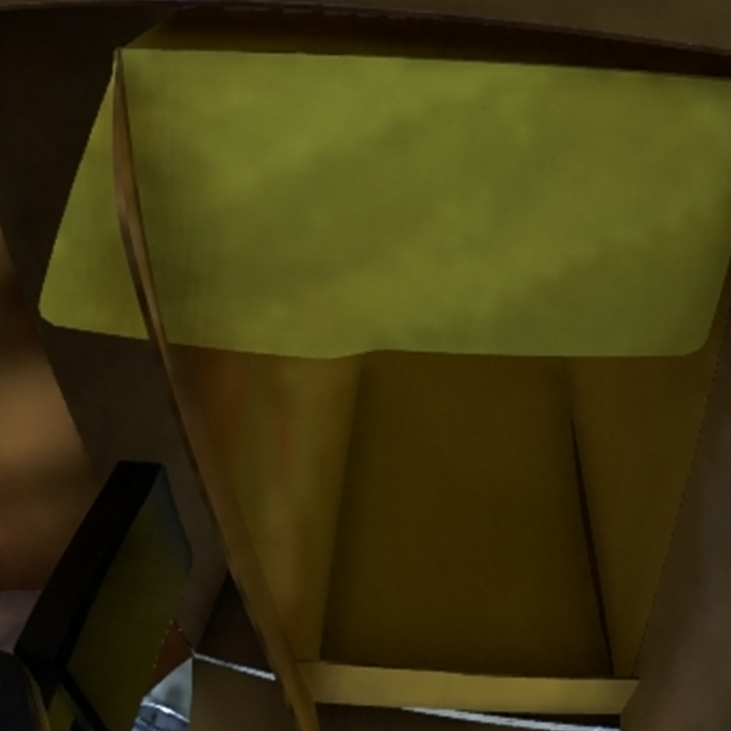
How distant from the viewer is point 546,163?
0.07m

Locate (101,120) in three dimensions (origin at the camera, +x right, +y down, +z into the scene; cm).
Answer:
(-2.6, -2.3, 7.0)

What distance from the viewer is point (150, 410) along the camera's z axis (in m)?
0.15

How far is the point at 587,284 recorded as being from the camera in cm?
6.9

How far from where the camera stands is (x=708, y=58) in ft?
0.23

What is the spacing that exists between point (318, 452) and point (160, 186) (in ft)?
0.37

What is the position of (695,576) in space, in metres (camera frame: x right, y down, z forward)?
(0.040, 0.028, 0.090)

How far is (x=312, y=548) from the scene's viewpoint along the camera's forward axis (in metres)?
0.17

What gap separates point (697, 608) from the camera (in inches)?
3.41

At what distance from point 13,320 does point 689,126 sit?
96mm

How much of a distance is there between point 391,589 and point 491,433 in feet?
0.19

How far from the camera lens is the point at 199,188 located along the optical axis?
0.07m

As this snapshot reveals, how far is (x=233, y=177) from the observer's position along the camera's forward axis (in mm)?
69

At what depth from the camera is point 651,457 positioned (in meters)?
0.12

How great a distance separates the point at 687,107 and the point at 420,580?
0.464 ft

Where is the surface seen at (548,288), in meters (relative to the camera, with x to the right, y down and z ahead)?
(0.017, -0.007, 0.069)
